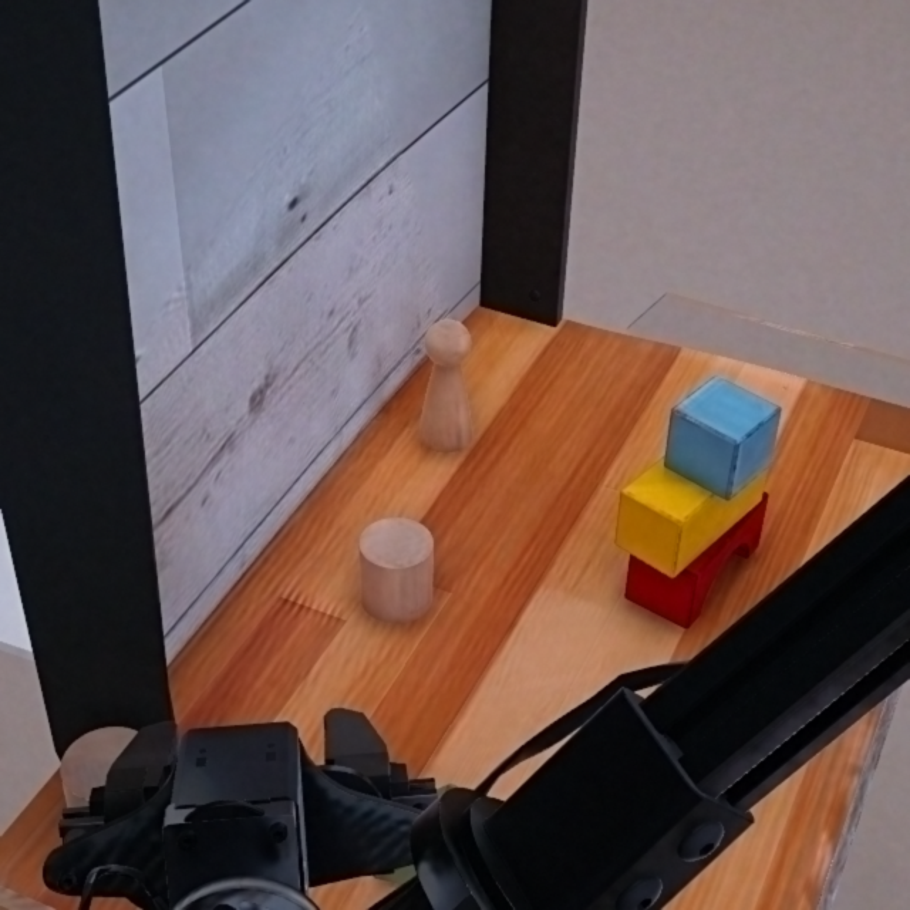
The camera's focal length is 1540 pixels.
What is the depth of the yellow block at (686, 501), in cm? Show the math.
Real size ≈ 3.9 cm
Edge pixels: (654, 464), (718, 537)
Apparent size = √((718 − 654)² + (537 − 464)²) = 97 px
Depth = focal length × real size ÷ apparent size = 1540 × 3.9 ÷ 97 = 61.9 cm
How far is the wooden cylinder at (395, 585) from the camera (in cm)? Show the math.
Real size ≈ 4.1 cm
Edge pixels: (395, 517), (395, 624)
Apparent size = 624 − 517 = 107 px
Depth = focal length × real size ÷ apparent size = 1540 × 4.1 ÷ 107 = 59.0 cm
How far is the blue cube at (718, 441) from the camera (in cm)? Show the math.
Real size ≈ 4.0 cm
Edge pixels: (697, 484), (745, 388)
Apparent size = √((745 − 697)² + (484 − 388)²) = 107 px
Depth = focal length × real size ÷ apparent size = 1540 × 4.0 ÷ 107 = 57.6 cm
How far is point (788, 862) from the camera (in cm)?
51.9
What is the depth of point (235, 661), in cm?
58.3
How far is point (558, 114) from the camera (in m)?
0.686
